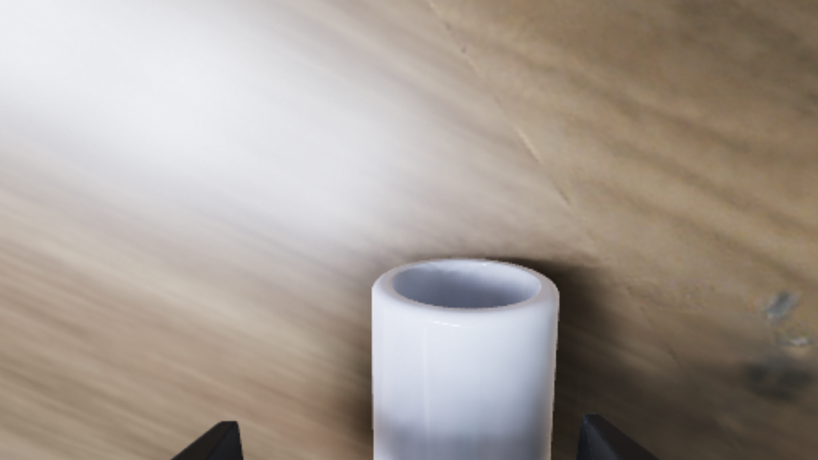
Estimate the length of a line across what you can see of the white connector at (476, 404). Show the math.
Actual size ≈ 3.1 cm
Edges: (373, 404), (552, 404)
Size in the image = 552 - 373 = 179 px
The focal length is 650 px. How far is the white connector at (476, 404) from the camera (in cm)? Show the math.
Distance from the camera = focal length × actual size / size in the image = 650 × 3.1 / 179 = 11.3 cm
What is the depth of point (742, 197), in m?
0.133
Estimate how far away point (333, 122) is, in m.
0.127
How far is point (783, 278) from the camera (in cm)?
13.7
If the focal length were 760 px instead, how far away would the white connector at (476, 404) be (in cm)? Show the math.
Distance from the camera = focal length × actual size / size in the image = 760 × 3.1 / 179 = 13.2 cm
